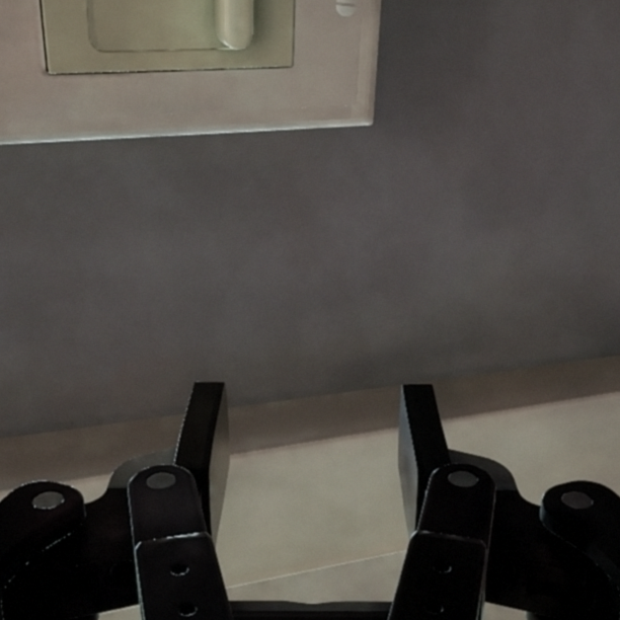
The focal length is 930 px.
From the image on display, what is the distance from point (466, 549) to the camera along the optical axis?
13.9 centimetres

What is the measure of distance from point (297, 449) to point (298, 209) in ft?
0.250

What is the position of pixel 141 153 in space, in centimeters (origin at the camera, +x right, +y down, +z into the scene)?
(-4.8, -4.5, 26.7)

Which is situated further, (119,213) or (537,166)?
(537,166)

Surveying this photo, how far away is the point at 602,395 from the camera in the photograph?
0.333 m

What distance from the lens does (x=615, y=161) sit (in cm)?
32.0

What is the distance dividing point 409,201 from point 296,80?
0.193ft

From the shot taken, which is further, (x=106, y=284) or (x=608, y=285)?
(x=608, y=285)

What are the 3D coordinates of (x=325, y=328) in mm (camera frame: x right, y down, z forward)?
(5, 6, 313)

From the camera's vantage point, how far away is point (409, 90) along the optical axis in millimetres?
285

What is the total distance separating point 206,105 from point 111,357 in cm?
8.5

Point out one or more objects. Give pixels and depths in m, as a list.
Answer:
- dimmer slider [239, 9]: 0.245 m

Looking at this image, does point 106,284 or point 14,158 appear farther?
point 106,284

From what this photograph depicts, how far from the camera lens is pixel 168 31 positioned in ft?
0.822

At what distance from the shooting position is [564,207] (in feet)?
1.055

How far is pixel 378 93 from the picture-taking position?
282 millimetres

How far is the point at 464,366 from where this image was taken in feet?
1.112

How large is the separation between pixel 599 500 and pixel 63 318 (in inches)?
7.00
